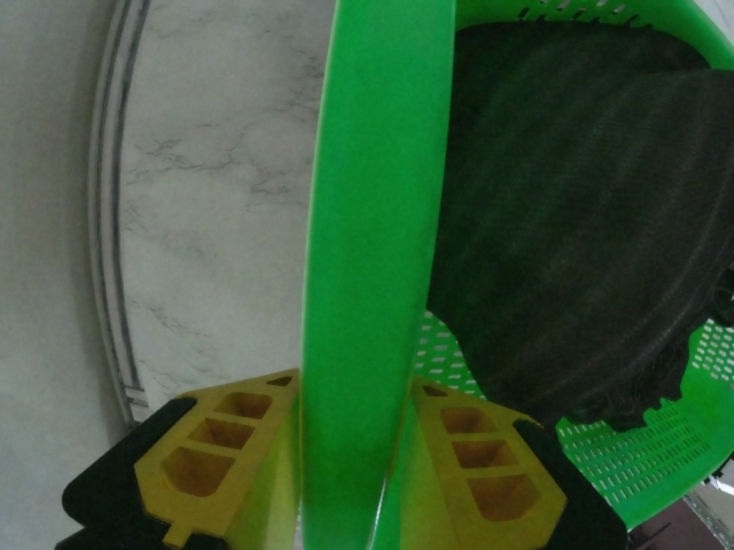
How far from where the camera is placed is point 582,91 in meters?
0.073

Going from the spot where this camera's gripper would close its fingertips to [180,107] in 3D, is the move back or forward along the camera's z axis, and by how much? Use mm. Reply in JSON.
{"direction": "forward", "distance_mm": 66}

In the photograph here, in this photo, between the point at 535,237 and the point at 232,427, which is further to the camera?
the point at 535,237

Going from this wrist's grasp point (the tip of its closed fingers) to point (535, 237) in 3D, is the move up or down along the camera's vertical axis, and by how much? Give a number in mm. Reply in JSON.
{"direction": "up", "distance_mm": 41}

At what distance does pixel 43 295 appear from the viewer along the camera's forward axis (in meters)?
0.158

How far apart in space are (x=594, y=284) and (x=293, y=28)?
0.645ft

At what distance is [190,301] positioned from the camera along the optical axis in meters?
0.197

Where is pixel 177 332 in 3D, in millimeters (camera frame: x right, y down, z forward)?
(-131, 40, 202)

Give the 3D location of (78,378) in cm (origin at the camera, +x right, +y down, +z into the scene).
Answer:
(-24.7, 8.9, 19.9)

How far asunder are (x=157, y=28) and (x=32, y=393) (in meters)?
0.261

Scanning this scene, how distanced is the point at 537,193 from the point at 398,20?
0.178ft

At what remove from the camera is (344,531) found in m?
0.074

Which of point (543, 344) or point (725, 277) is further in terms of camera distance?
point (725, 277)

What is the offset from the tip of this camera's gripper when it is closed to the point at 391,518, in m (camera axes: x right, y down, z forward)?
(0.013, 0.076, 0.027)

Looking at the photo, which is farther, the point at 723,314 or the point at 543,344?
the point at 723,314

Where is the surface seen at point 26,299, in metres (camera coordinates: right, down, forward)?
(-0.230, 0.017, 0.140)

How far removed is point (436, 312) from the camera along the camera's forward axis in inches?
4.83

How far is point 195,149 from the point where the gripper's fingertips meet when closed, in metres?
0.163

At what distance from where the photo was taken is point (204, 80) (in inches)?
6.15

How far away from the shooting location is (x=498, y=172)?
0.291 ft

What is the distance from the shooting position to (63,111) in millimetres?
147

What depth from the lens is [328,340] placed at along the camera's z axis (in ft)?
0.197

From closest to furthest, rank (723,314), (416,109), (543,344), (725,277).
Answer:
(416,109), (543,344), (725,277), (723,314)

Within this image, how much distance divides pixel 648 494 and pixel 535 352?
0.609 ft

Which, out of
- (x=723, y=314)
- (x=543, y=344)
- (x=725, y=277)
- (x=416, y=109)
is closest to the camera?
(x=416, y=109)
